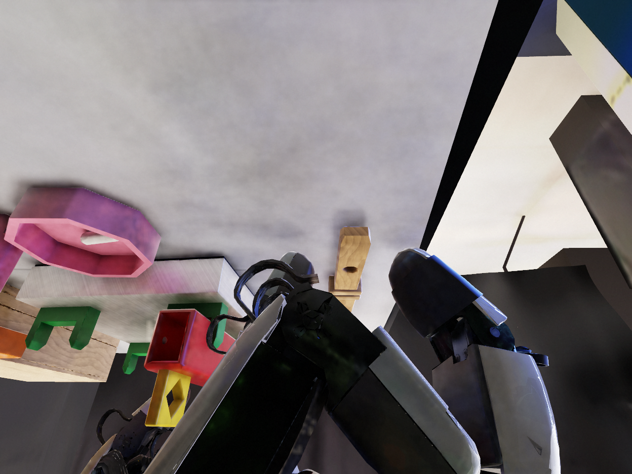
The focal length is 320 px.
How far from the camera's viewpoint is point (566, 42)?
1.717 feet

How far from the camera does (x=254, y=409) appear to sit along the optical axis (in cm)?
6.7

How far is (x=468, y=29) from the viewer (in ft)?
0.262

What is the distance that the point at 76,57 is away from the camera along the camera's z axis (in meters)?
0.087

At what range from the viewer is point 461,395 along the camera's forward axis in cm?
11.8

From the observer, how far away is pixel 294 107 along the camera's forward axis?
0.100 metres

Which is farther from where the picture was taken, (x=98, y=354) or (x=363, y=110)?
(x=98, y=354)

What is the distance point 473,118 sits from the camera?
0.346 feet

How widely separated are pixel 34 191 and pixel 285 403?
0.140 meters

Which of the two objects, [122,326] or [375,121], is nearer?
[375,121]

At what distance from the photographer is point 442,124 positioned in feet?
0.342

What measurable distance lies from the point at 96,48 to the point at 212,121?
0.111ft

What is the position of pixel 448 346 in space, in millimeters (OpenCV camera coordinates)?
(59, 49, 140)

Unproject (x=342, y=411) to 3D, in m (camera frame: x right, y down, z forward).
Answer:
(0.005, 0.035, 0.064)

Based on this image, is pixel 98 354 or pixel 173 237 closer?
pixel 173 237

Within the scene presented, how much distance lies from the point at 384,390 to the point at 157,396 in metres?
0.126

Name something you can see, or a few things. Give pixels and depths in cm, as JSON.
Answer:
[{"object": "wooden sword", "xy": [347, 287], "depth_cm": 19.3}, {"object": "dish", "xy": [51, 215], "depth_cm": 12.6}]

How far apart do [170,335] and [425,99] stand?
0.163m
